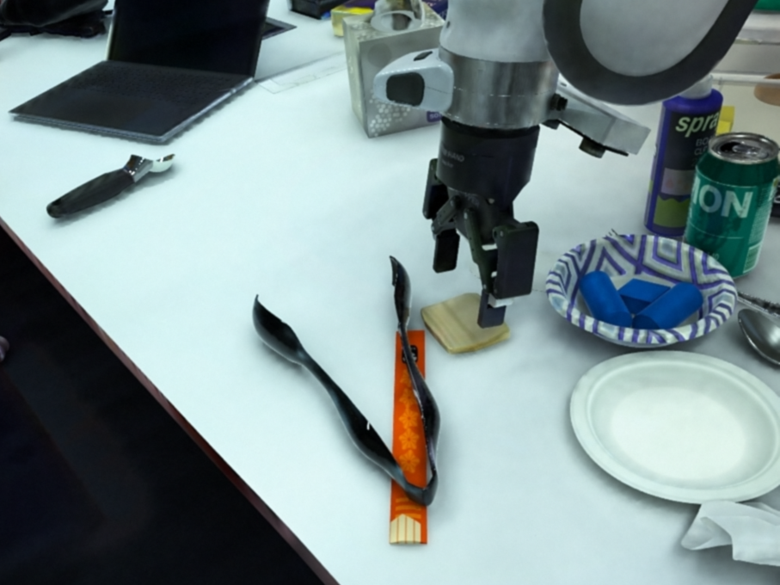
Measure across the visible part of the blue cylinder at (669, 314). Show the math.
Actual size ≈ 2.8 cm
Opposite edges: (657, 298), (678, 325)
Apparent size = sqrt((678 - 657)^2 + (325 - 298)^2) = 34 px
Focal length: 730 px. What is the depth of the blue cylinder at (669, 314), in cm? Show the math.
Distance from the camera = focal length * actual size / apparent size = 730 * 2.8 / 34 = 60.1 cm
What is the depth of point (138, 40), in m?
1.310
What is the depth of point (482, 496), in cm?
52.7
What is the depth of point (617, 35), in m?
0.378
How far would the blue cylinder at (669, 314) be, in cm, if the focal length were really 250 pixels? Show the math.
Distance from the camera = focal length * actual size / apparent size = 250 * 2.8 / 34 = 20.6 cm
